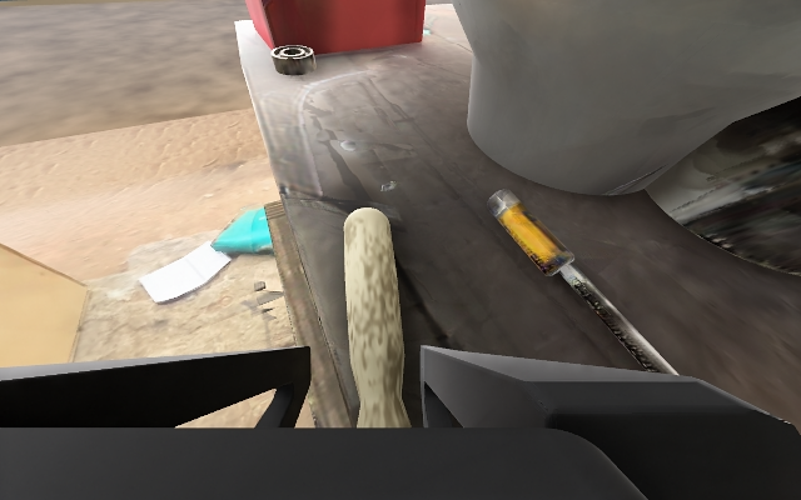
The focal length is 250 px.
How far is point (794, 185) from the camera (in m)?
0.108
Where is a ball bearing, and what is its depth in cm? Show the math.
Pixel: (287, 56)
Edge pixels: (274, 63), (314, 57)
Size in the image = sqrt((314 - 274)**2 + (63 - 57)**2) = 40 px
Actual size ~ 4.0 cm
Distance from the camera = focal length * actual size / size in the image = 250 * 4.0 / 40 = 25.0 cm
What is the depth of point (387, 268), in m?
0.100
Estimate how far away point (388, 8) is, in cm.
29.0
